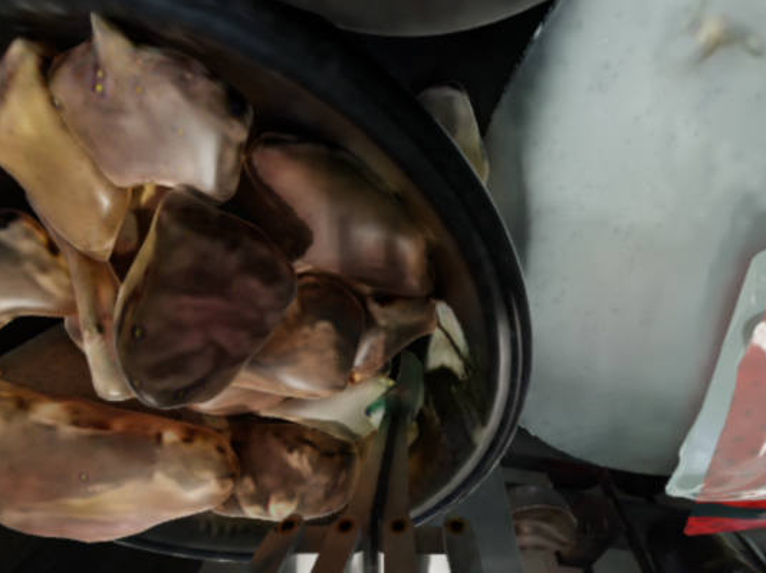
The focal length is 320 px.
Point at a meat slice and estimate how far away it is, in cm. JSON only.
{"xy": [111, 85], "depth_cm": 8.7}
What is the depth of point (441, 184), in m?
0.10
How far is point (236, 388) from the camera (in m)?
0.15
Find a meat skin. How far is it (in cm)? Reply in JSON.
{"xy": [0, 91], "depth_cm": 9.0}
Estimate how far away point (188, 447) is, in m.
0.14
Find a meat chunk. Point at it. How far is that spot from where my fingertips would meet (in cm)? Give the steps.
Where the fingertips would meet: pixel (395, 432), depth ≈ 18.2 cm
Meat chunk: pixel (127, 466), depth ≈ 13.5 cm
Ahead = object depth − fingertip depth = 13.5 − 18.2 = -4.7 cm
Right of the fingertips ≈ -11.0 cm
Down from the fingertips ≈ -0.8 cm
Distance = √(ahead² + right² + down²) = √((-4.7)² + (-11.0)² + (-0.8)²) = 12.0 cm
